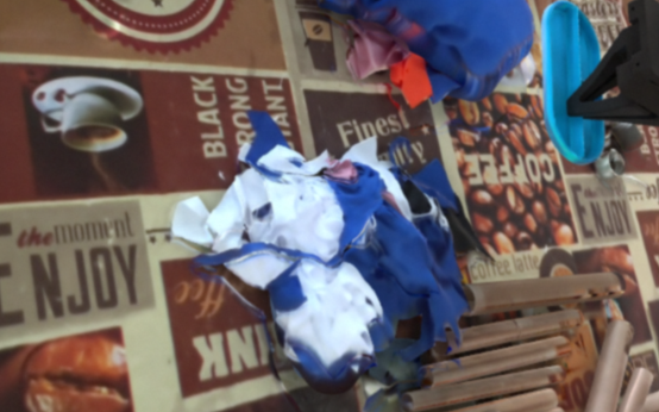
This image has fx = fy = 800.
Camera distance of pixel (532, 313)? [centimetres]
79cm

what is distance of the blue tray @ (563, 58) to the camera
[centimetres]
65cm

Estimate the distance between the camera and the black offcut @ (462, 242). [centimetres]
73cm

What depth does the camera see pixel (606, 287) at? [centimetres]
82cm

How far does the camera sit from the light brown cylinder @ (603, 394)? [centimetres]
76cm

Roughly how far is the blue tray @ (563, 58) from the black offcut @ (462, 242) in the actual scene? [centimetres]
19cm

